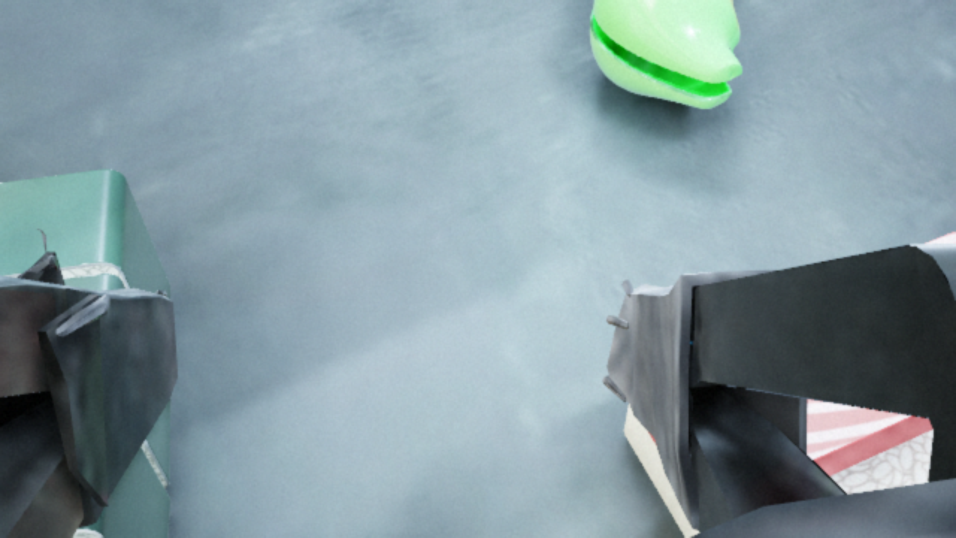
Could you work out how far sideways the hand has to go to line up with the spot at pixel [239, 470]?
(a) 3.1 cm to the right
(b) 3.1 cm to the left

b

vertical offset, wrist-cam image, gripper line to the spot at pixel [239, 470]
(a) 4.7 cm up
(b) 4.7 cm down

b

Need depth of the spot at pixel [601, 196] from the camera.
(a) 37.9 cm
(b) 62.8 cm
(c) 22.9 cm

c

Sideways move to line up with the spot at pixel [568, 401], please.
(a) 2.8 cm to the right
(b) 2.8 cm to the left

a

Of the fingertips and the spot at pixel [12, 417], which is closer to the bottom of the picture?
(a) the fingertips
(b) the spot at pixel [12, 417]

b

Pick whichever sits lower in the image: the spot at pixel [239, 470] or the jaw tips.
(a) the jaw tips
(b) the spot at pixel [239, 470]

b

